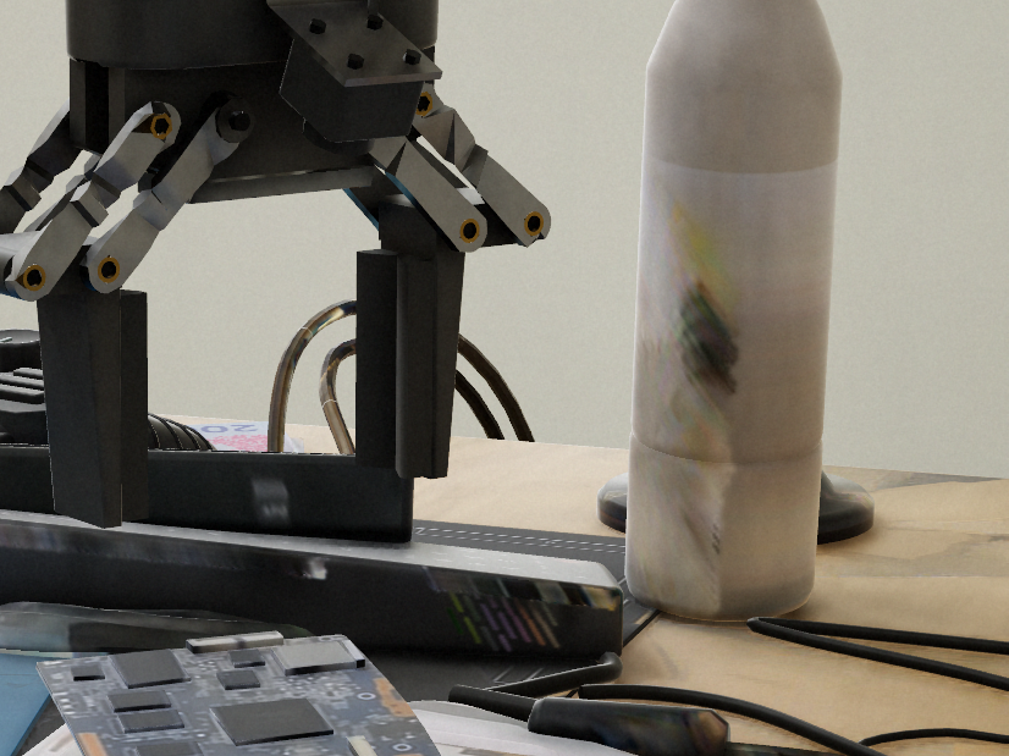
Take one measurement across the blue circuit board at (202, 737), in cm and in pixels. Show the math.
True size ~ 7.6 cm
Endpoints: (72, 736), (432, 741)
Apparent size = sqrt((432 - 72)**2 + (741 - 736)**2) = 360 px
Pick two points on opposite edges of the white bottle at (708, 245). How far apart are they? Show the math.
True size ~ 5.2 cm
Endpoints: (638, 242), (832, 251)
Apparent size = sqrt((832 - 638)**2 + (251 - 242)**2) = 194 px
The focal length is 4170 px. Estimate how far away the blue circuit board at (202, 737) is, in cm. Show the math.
Distance = focal length * true size / apparent size = 4170 * 7.6 / 360 = 88.0 cm
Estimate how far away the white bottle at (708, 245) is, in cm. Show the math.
Distance = focal length * true size / apparent size = 4170 * 5.2 / 194 = 111.8 cm
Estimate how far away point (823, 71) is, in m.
1.108
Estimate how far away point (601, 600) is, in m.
1.089
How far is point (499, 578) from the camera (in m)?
1.092
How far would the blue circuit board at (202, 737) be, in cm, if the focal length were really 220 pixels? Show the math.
Distance = focal length * true size / apparent size = 220 * 7.6 / 360 = 4.6 cm
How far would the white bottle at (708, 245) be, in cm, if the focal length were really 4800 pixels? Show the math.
Distance = focal length * true size / apparent size = 4800 * 5.2 / 194 = 128.7 cm
